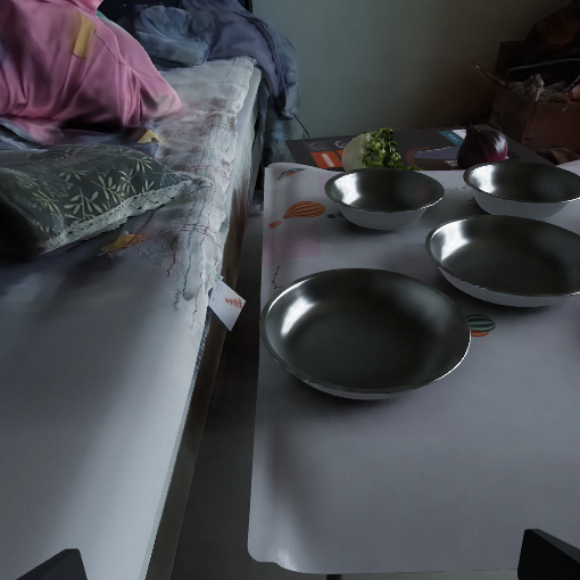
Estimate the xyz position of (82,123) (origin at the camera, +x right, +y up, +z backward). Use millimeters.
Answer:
(-385, 292, -909)

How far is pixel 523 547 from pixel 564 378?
13.94 inches

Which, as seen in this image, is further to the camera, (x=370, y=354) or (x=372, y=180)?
(x=372, y=180)

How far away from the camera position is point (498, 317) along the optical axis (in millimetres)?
470

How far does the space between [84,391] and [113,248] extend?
0.217m

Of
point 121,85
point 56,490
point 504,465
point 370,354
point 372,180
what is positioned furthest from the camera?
point 121,85

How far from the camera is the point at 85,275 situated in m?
0.446

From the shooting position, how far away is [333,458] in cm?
32.9

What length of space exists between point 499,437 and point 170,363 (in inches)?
10.22

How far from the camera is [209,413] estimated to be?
0.973m

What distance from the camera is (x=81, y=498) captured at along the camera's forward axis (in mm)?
233

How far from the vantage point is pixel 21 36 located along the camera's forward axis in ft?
2.539

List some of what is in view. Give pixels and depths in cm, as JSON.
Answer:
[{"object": "pink quilt", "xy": [13, 31], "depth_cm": 77.2}, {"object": "pillow", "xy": [44, 203], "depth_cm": 49.4}, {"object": "steel dish", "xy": [389, 345], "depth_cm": 43.5}, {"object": "steel bowl", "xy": [354, 188], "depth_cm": 71.6}]

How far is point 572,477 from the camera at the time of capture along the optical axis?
31.4 centimetres

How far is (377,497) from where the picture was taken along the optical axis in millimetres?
309

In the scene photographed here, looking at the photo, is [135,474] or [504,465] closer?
[135,474]

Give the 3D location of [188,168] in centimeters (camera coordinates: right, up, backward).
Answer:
(-14.9, 16.5, -70.8)

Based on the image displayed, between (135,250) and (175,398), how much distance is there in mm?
200
